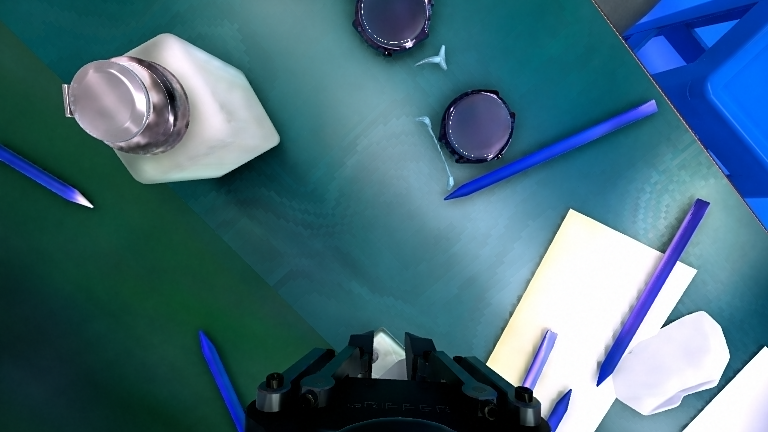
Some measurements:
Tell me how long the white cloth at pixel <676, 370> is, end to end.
3.5 in

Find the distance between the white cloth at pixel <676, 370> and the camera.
10.1 in

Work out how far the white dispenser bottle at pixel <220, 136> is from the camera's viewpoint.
6.4 in

